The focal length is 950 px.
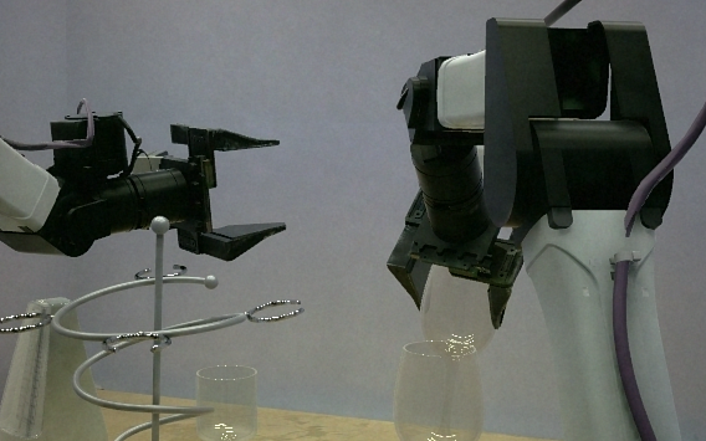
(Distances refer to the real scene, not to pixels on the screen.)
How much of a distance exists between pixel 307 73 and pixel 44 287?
20.06 inches

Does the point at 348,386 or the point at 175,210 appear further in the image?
the point at 348,386

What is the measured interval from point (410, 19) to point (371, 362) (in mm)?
468

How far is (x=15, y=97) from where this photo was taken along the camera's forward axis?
133.4cm

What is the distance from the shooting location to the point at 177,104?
1.38 m

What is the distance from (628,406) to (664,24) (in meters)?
0.79

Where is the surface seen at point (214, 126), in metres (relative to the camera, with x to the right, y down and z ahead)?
(-0.200, -0.137, 1.364)

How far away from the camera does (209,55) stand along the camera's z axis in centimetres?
136.0

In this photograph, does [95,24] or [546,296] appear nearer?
[546,296]

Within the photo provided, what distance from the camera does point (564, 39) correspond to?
576 millimetres

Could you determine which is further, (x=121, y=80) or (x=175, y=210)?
(x=121, y=80)

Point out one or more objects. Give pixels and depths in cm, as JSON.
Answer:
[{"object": "clear wine glass", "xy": [424, 399], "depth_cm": 77.1}, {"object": "silver wine glass rack", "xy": [160, 334], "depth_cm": 65.5}]

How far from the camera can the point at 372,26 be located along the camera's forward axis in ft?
4.19

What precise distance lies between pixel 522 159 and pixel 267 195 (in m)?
0.85

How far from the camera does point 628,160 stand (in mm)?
526

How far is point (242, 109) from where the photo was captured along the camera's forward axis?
1347mm

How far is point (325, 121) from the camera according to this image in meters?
1.31

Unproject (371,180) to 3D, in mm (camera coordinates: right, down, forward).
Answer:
(25, -54, 1290)
